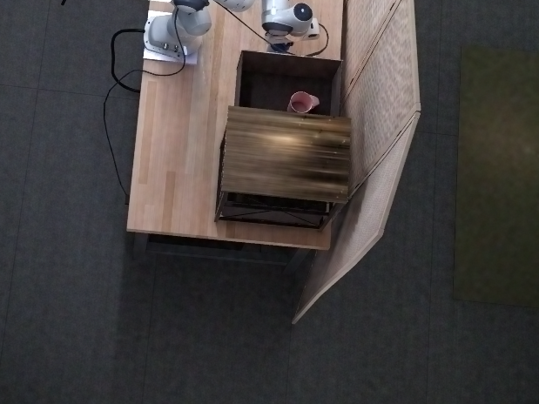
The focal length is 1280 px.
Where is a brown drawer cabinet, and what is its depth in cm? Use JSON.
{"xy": [257, 152], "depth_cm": 437.3}
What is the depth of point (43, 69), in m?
5.70
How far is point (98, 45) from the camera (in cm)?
575.7
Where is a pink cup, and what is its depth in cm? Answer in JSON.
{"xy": [305, 101], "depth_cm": 464.1}
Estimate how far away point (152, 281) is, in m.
5.48
